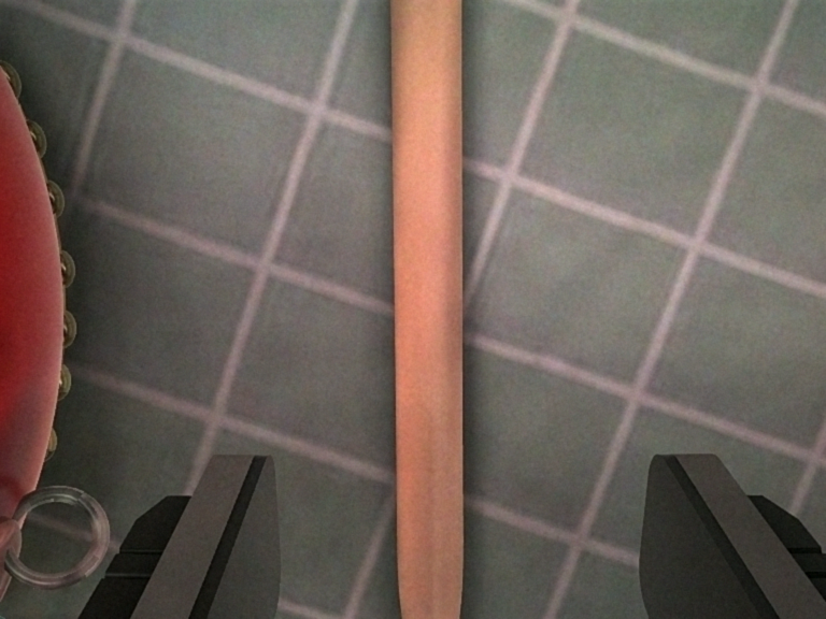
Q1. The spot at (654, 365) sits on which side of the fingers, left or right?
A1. right

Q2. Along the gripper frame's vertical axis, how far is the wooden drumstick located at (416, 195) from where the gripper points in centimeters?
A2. up by 2.6

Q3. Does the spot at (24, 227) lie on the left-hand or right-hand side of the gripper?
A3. left

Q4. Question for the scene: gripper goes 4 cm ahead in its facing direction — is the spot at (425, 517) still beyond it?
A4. Yes.

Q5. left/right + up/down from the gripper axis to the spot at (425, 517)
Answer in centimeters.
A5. left by 0.3; down by 4.3

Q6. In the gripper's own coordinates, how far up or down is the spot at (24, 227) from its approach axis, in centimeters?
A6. up by 2.8

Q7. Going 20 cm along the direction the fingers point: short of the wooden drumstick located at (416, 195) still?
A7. No.

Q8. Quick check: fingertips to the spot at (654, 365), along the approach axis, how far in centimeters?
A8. 9.2

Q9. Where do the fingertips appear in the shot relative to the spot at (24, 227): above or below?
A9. Below.

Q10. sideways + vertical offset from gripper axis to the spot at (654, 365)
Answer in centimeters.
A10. right by 5.1; down by 1.6

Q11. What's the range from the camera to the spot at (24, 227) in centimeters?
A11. 13.4

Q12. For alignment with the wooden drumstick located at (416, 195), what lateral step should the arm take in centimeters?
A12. left by 0.5

